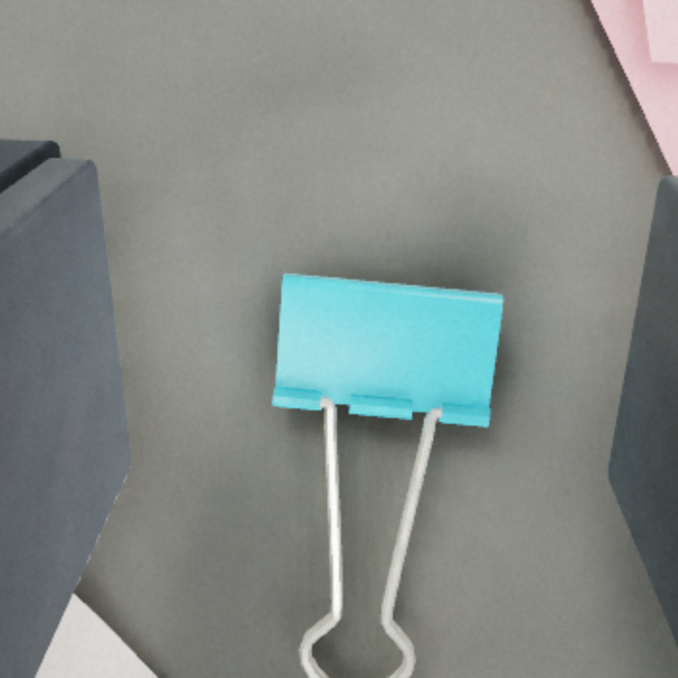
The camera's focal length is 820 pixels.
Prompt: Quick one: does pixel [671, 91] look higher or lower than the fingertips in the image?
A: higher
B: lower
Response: A

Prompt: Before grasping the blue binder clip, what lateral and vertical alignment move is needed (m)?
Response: 0.002 m to the right, 0.014 m down.

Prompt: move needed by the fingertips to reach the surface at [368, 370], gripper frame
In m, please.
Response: 0.001 m to the left, 0.016 m down, 0.022 m forward.

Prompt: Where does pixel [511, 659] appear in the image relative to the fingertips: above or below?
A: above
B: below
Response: B

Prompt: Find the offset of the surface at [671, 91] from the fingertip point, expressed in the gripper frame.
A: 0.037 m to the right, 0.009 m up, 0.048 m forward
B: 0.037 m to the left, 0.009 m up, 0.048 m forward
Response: A

